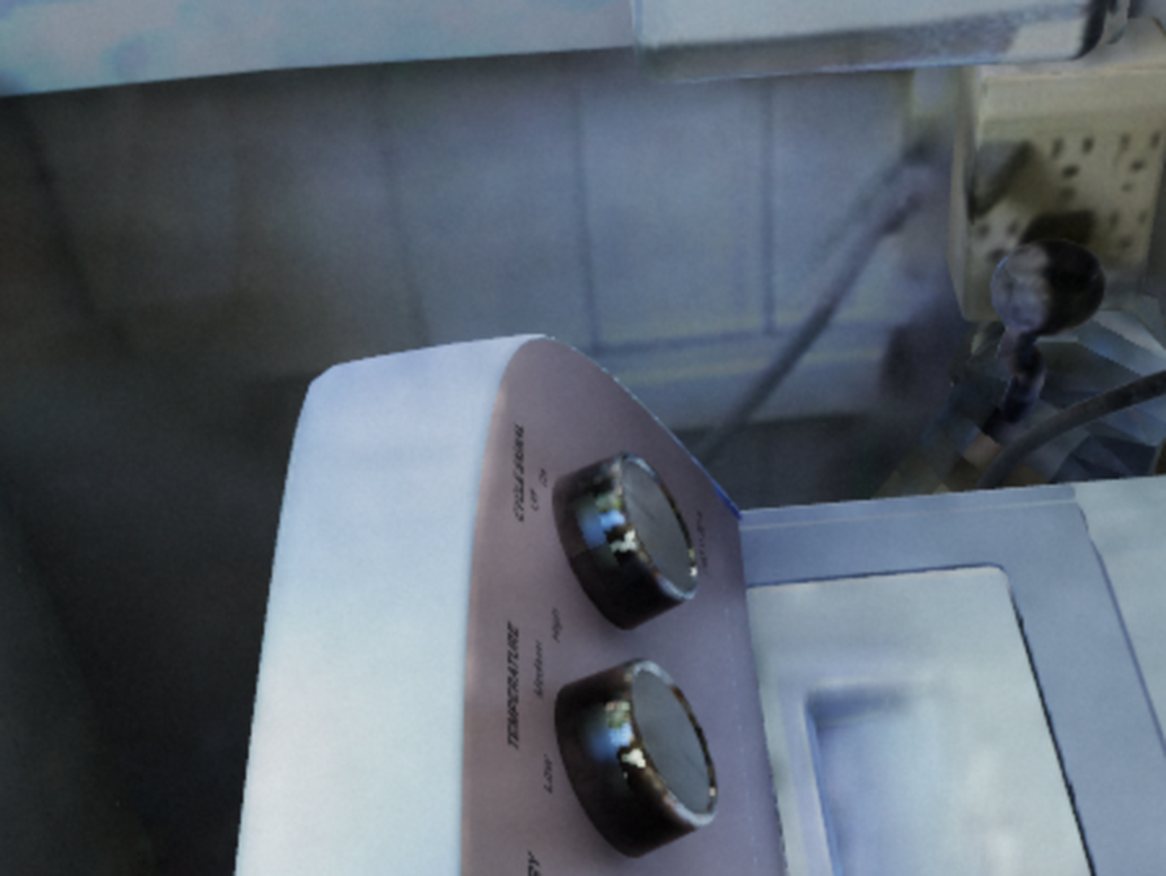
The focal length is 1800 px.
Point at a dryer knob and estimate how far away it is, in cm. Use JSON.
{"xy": [636, 584], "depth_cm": 53.1}
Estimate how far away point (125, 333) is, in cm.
79.3
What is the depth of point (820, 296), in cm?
81.3
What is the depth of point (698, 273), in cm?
79.7
